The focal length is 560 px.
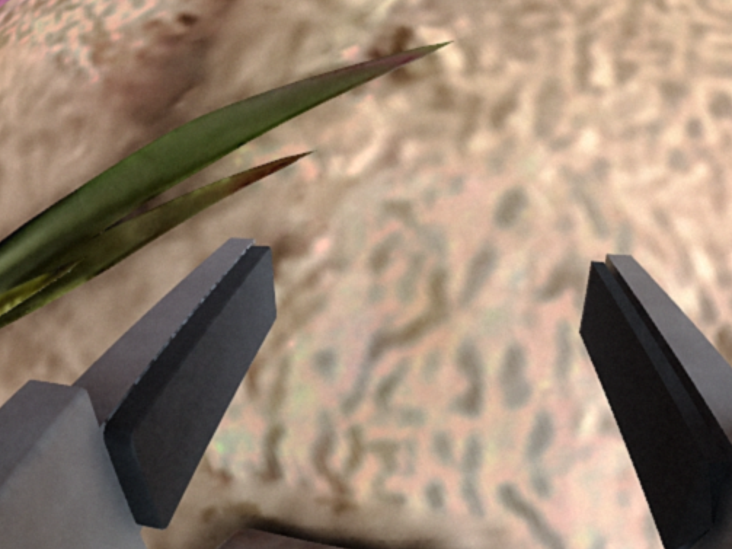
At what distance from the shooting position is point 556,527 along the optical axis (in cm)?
16.5

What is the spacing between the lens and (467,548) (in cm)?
16.8

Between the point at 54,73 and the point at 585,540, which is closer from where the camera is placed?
the point at 585,540

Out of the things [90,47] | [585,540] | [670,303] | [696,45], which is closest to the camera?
[670,303]

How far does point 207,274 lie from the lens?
0.07 metres

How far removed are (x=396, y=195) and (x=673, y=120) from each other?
0.358 ft

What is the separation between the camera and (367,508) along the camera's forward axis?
6.91 inches

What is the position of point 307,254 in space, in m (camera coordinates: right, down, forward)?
(-0.020, -0.007, 0.194)

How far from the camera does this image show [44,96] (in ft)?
0.75

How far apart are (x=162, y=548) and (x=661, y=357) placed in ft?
0.63

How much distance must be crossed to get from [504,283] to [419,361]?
38mm

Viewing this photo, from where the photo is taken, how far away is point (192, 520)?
0.18 metres

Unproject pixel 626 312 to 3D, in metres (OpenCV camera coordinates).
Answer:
(0.031, 0.005, 0.062)

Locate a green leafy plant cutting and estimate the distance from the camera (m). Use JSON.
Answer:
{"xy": [58, 249], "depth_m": 0.202}

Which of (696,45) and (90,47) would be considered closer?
(696,45)

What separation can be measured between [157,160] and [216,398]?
0.542ft

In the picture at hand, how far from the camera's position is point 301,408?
0.606 ft

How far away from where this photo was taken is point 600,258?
179 millimetres
